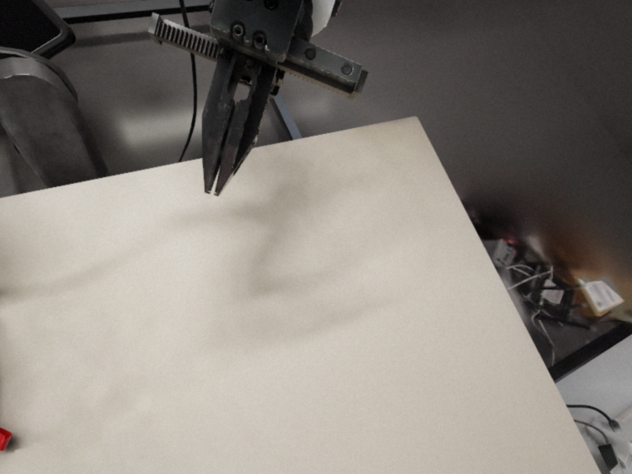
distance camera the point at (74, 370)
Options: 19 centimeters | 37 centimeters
19 centimeters
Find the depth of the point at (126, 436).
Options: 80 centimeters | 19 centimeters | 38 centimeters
19 centimeters
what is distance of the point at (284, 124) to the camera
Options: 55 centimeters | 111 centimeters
111 centimeters
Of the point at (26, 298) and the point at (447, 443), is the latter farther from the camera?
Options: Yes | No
Yes
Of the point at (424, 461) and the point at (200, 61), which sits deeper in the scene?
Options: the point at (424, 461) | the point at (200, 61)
the point at (200, 61)
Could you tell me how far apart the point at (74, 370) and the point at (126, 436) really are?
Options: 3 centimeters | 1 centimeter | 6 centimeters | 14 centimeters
6 centimeters
